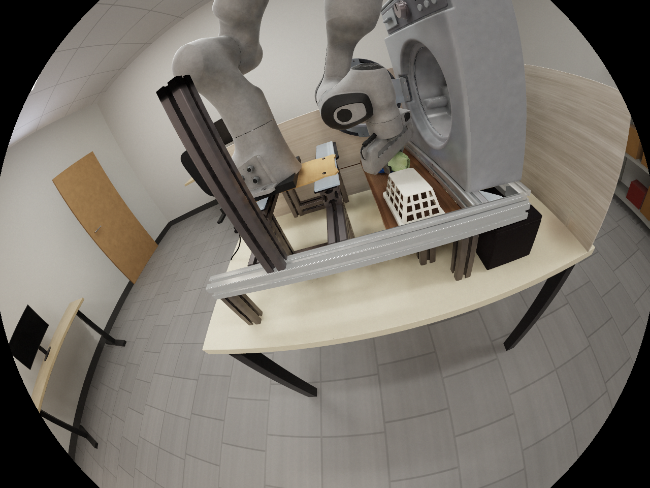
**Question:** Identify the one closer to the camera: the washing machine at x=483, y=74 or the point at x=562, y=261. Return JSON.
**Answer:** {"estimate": "washing machine at x=483, y=74"}

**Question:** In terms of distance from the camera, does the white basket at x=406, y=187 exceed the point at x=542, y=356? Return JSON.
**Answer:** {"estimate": false}

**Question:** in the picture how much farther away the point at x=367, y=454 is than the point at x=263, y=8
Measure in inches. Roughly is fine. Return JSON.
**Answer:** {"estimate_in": 17}

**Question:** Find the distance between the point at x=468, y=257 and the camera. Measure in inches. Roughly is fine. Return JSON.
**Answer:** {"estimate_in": 16}

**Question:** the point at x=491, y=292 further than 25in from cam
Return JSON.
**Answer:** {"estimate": false}

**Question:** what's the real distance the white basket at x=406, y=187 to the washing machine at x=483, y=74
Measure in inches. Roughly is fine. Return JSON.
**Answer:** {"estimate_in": 10}

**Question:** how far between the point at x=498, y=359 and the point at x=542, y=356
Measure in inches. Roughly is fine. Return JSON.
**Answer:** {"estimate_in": 11}

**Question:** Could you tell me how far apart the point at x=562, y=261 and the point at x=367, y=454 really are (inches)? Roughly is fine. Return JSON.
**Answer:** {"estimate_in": 41}

